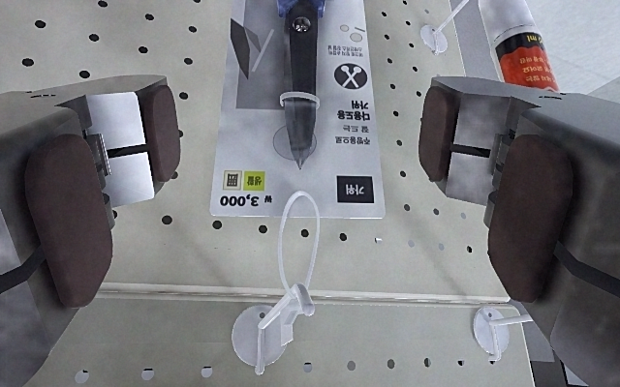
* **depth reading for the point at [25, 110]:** 0.07 meters.
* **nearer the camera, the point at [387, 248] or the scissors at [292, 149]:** The scissors at [292, 149].
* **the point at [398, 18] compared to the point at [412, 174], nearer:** The point at [412, 174].
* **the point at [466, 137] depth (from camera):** 0.11 meters.
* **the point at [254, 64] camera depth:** 0.19 meters.
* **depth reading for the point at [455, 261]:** 0.29 meters.
